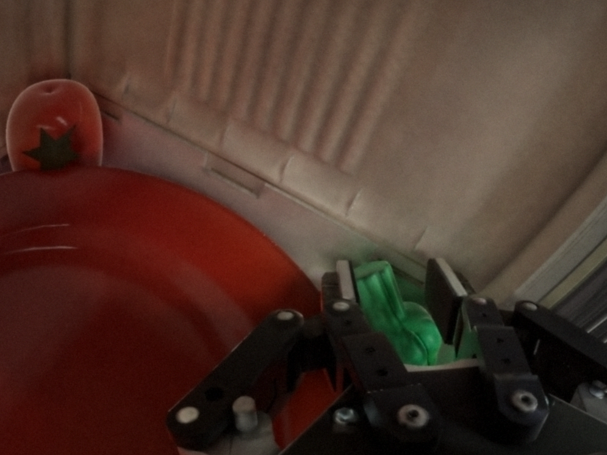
true distance the spot at pixel (x=592, y=171) to the toy tomato at (x=54, y=117): 243 millimetres.
lens-to-toy tomato at (x=54, y=117) distance: 163 millimetres.
depth at the spot at pixel (x=372, y=176): 170 millimetres.
depth at the spot at pixel (x=214, y=82): 174 millimetres.
sensor-to-spot at pixel (x=558, y=157) distance: 122 millimetres.
nearer item, the spot at pixel (x=469, y=198) vs the spot at pixel (x=63, y=68): The spot at pixel (x=469, y=198).
